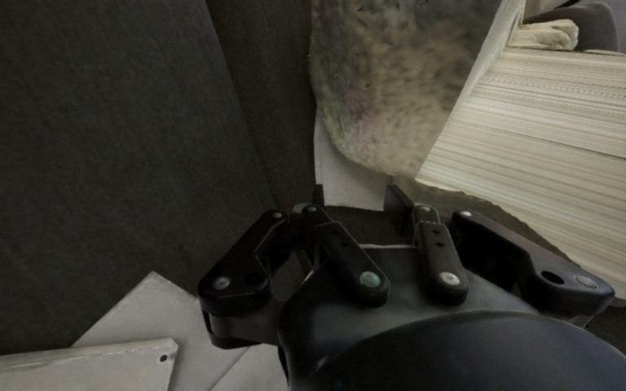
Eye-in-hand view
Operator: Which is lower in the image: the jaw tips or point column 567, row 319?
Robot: point column 567, row 319
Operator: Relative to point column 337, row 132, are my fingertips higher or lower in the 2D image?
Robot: lower
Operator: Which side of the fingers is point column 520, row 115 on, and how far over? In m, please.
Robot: 0.228 m to the right
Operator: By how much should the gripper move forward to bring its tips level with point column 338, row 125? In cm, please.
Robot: roughly 8.3 cm
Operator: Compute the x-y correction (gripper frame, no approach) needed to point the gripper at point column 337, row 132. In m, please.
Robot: 0.003 m to the left / 0.033 m up
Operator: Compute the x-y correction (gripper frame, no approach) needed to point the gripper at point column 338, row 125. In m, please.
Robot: 0.002 m to the left / 0.041 m up
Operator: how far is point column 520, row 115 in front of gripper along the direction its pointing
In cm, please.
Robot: roughly 14.0 cm
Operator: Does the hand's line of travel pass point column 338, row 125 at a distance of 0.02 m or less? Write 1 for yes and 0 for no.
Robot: 0
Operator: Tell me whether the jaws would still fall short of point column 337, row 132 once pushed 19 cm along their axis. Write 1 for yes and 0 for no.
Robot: 0
